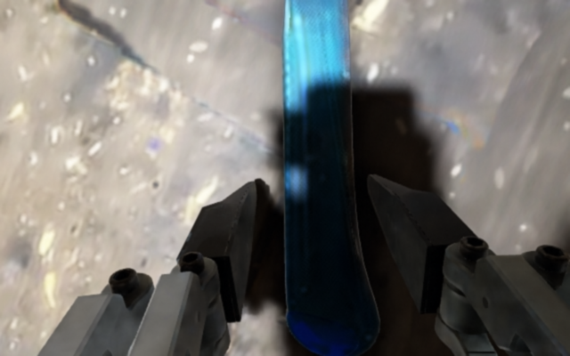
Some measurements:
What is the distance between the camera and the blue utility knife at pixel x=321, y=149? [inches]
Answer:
5.0 inches, roughly.
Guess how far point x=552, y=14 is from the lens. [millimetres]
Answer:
138 millimetres or so.
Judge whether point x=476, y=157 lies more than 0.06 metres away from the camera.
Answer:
yes
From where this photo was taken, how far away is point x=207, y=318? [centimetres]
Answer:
Maybe 6.9 centimetres.
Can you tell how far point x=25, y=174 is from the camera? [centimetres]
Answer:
14.7 centimetres, roughly.
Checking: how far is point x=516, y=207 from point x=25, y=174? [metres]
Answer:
It comes to 0.215 metres.
